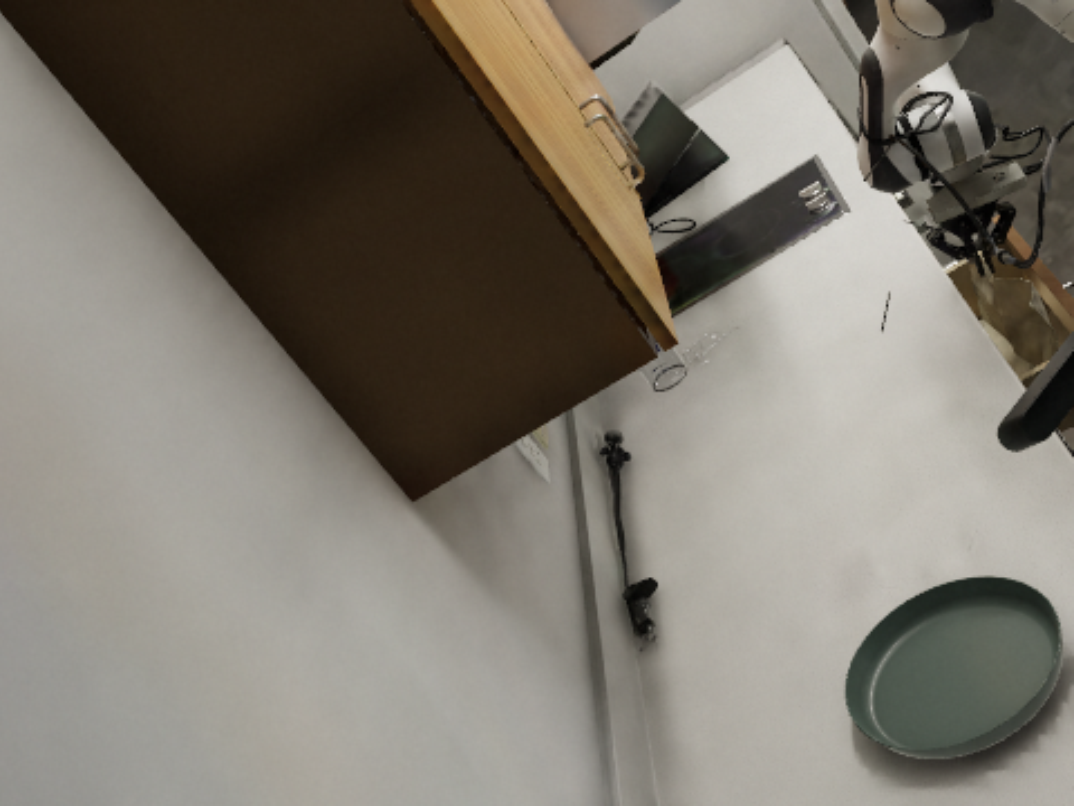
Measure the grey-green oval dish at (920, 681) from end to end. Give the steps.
Real size ≈ 24.7 cm
Edge pixels: (852, 720), (1058, 618)
Size in the image = √((1058 − 852)² + (720 − 618)²) = 230 px
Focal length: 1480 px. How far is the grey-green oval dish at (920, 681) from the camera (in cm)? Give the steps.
Depth = focal length × real size ÷ size in the image = 1480 × 24.7 ÷ 230 = 158.9 cm
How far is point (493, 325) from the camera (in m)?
1.591
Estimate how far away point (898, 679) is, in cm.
170.8
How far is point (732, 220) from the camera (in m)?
2.946
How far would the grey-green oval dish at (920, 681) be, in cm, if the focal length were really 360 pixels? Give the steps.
Depth = focal length × real size ÷ size in the image = 360 × 24.7 ÷ 230 = 38.7 cm
